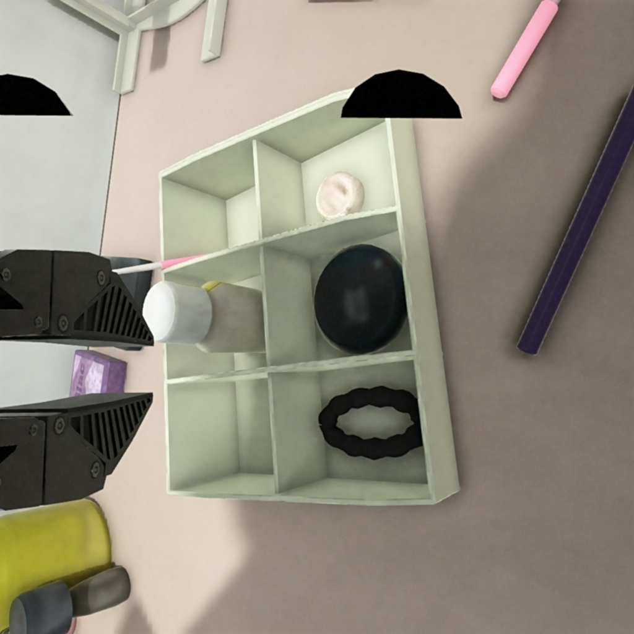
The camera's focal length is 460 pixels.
the spot at column 121, row 467 rearward offset from the spot at column 361, row 483: 18.7 cm
the flat pink brush at pixel column 551, row 7 to the black hair tie at pixel column 344, row 405 dist: 22.9 cm
3D dist the spot at column 204, row 187 to the spot at column 121, row 467: 28.8 cm
the flat pink brush at pixel column 551, row 7 observed depth: 21.9 cm
depth order the black hair tie at pixel column 344, row 405 vs the spot at column 204, row 187 - farther: the spot at column 204, row 187
distance from camera to the spot at column 428, row 515: 24.6 cm
the spot at column 508, row 482 depth: 22.2 cm
lens-to-spot at column 436, row 387 distance: 23.4 cm
